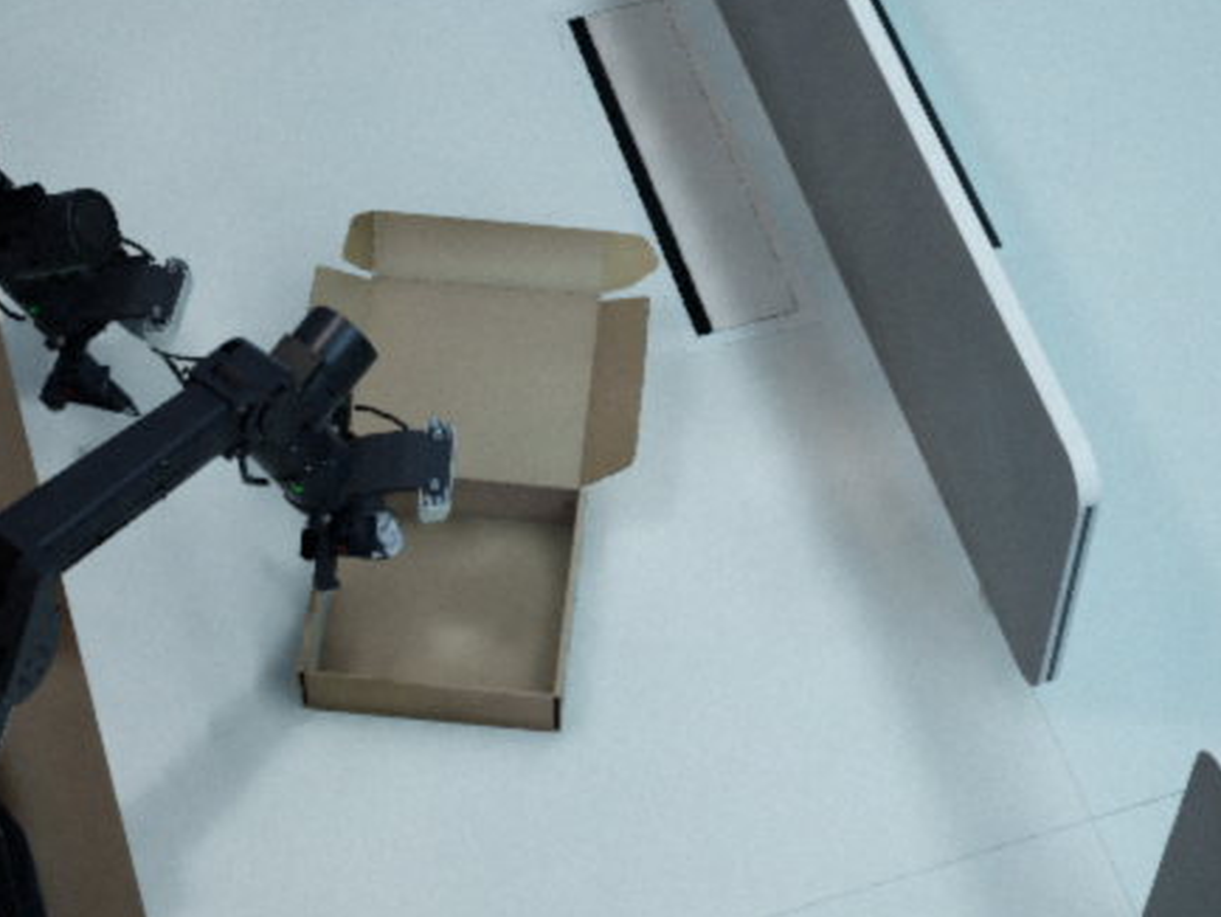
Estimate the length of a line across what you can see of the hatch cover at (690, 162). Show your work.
Physical span: about 7.6 cm
Opposite edges: (652, 179), (728, 147)
Span in pixels = sqrt((728 - 652)^2 + (179 - 147)^2) = 82 px
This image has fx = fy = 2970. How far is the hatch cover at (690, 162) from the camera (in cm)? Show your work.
Distance from the camera = focal length * physical span / span in pixels = 2970 * 7.6 / 82 = 275.3 cm
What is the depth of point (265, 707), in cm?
231.7
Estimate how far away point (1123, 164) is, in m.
2.64
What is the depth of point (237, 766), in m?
2.29
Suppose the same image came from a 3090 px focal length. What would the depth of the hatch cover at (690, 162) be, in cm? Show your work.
Distance from the camera = focal length * physical span / span in pixels = 3090 * 7.6 / 82 = 286.4 cm
